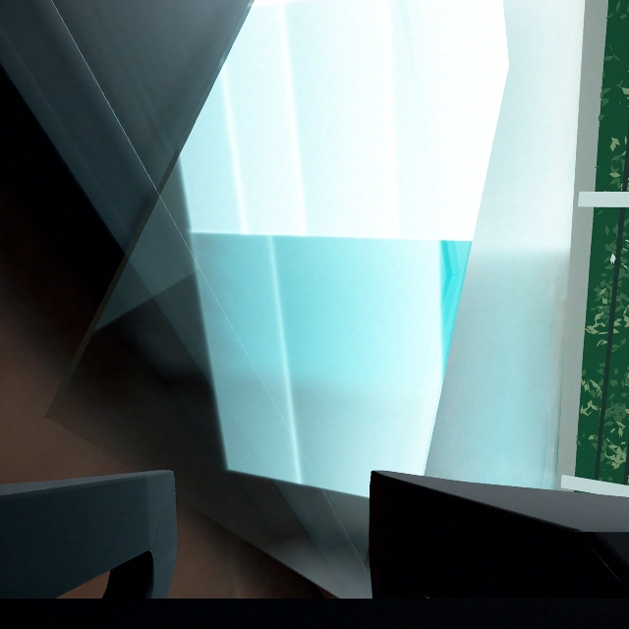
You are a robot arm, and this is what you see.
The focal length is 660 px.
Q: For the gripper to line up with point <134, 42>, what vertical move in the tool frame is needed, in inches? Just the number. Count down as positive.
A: -3.3
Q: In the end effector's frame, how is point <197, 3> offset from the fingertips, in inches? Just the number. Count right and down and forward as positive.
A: -1.0, -3.9, 3.7
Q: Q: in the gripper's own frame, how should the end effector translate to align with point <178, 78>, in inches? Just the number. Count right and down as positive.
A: -1.1, -3.1
